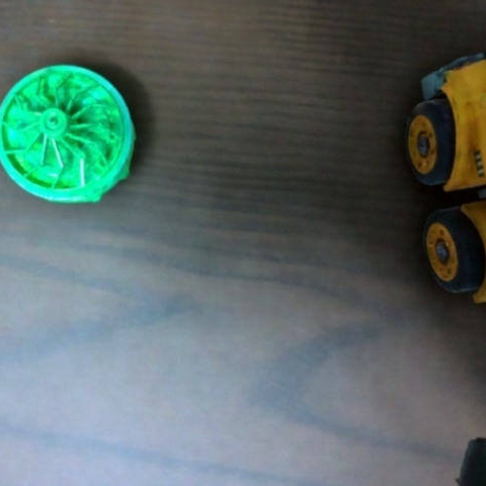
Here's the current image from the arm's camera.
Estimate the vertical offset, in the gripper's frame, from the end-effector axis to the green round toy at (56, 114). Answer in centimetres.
4.9 centimetres up

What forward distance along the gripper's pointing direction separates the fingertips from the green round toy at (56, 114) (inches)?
roughly 4.1 inches

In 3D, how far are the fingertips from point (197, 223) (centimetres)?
roughly 12.2 centimetres

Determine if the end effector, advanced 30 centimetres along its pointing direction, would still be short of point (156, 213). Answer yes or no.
no

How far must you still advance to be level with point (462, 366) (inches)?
roughly 4.0 inches

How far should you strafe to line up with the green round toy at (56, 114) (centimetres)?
5.8 centimetres to the left

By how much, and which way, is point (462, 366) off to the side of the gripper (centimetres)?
10.0 centimetres to the right

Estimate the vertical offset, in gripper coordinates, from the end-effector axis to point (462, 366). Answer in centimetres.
5.0 centimetres down

